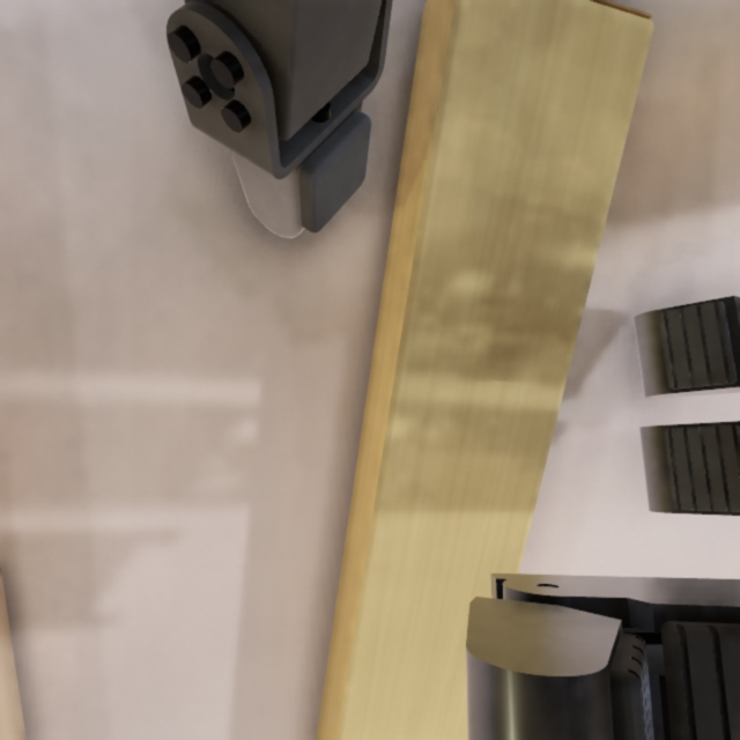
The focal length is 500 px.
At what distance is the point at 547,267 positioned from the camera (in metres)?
0.116

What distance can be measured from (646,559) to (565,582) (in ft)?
0.433

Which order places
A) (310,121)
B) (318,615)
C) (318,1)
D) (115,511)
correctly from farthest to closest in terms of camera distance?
(318,615)
(115,511)
(310,121)
(318,1)

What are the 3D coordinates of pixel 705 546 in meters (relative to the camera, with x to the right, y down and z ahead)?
(0.124, 0.065, 0.186)

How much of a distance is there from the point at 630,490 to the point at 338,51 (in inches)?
6.27

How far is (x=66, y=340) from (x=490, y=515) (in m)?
0.112

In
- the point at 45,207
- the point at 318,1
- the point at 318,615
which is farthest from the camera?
the point at 318,615

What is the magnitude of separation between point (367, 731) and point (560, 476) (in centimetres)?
9.4

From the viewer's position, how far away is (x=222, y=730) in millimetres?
157

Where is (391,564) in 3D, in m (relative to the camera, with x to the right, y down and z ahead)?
(0.005, 0.050, 0.128)

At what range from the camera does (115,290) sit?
0.379 feet

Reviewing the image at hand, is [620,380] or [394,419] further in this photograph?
[620,380]

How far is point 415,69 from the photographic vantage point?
4.53 inches

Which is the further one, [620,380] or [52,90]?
[620,380]

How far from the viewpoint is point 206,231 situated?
117mm

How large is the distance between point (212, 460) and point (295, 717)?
9.5 centimetres

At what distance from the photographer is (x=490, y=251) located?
112mm

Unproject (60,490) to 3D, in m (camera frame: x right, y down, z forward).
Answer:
(-0.077, 0.030, 0.125)

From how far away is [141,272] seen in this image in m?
0.116

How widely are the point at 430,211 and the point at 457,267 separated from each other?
14 millimetres

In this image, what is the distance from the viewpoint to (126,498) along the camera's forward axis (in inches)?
5.10

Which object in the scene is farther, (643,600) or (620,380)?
(620,380)

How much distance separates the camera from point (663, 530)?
7.03 inches
